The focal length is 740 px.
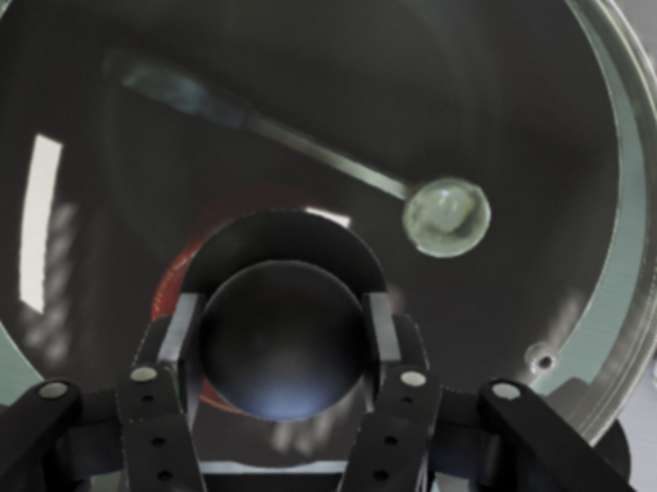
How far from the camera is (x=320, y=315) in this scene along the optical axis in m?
0.183

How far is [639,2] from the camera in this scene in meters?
0.348

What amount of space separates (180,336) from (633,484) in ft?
1.248

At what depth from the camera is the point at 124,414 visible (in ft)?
0.483

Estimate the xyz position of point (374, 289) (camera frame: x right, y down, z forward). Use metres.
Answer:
(0.013, 0.012, 0.208)

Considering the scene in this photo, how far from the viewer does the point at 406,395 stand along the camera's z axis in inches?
6.14

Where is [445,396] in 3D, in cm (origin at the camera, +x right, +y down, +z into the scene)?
(2.6, 3.3, 16.4)

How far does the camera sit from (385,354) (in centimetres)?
17.2

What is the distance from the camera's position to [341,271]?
0.202 metres

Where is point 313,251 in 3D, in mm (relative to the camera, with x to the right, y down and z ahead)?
(-4, 1, 200)

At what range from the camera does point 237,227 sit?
20.0 cm

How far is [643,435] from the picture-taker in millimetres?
448

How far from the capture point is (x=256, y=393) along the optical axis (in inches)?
7.48
